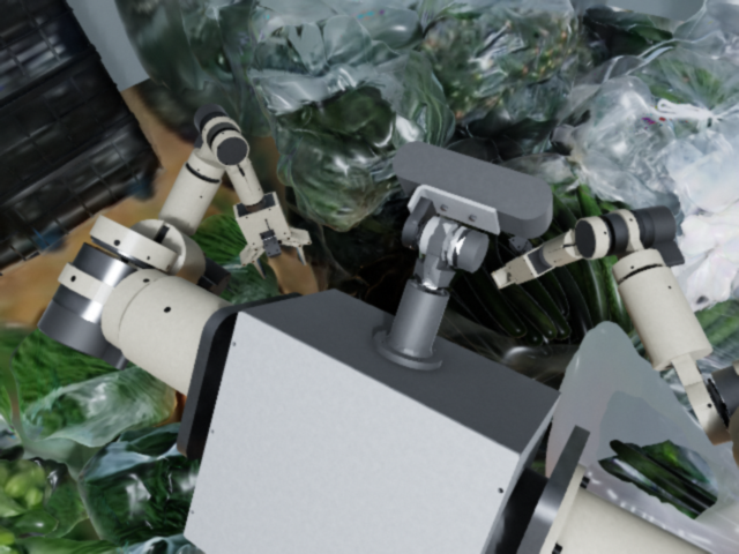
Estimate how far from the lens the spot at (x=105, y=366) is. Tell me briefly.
Roughly 1.60 m from the viewpoint.
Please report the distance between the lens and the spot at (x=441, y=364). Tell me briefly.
It's 0.58 m away.
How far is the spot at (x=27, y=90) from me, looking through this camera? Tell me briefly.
The spot at (x=27, y=90) sits about 2.02 m away.
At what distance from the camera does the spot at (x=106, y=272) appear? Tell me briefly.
0.73 m, roughly.
